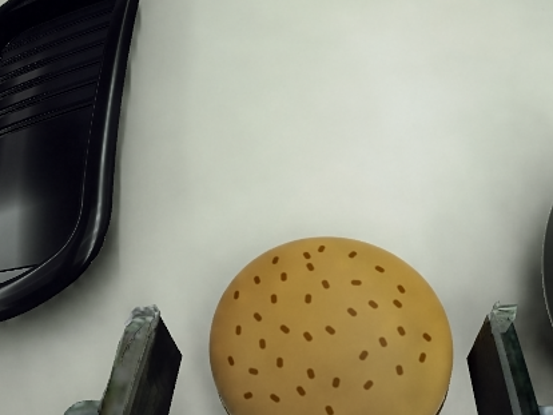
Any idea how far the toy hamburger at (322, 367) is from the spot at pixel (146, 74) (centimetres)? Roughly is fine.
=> 20
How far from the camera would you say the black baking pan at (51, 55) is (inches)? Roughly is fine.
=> 10
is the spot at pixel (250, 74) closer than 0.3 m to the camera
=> Yes
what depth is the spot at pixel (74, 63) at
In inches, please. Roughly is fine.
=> 10
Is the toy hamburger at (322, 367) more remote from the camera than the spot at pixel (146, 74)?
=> No
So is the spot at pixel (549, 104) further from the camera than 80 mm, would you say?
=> Yes
